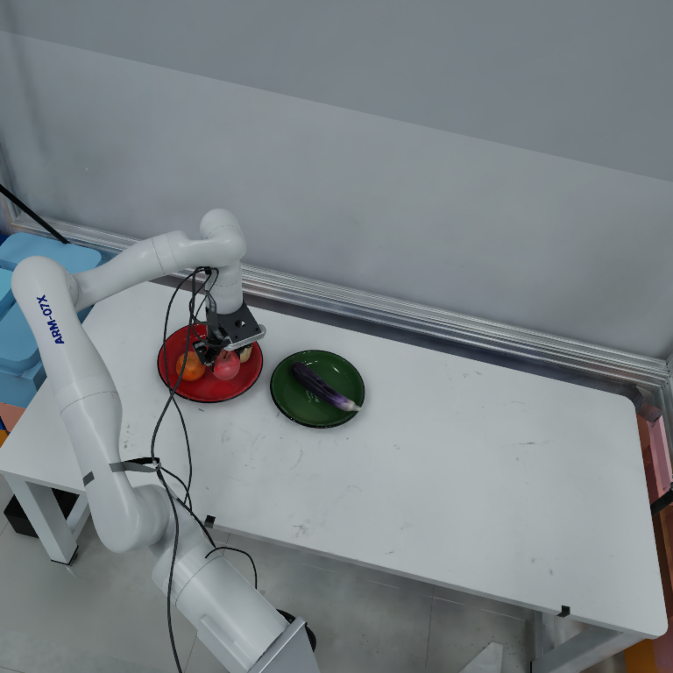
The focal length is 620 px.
Q1. What is the distance between the camera and the purple eggplant @ 336,399?
1) 1.3 feet 2) 0.7 feet 3) 2.5 feet 4) 4.7 feet
A1. 4

Q2. When you look at this photo, can you tell me which of the two, point 508,378 or point 558,79, is positioned farther away from the camera that took it?
1) point 508,378 2) point 558,79
A2. 1

Q3. How much farther from the camera is point 131,194 than point 491,579?
1) 0.2 feet 2) 0.7 feet 3) 0.3 feet 4) 1.5 feet
A3. 4

Q4. How far from the camera would you say point 255,34 is?
1) 6.1 feet 2) 4.3 feet
A4. 2

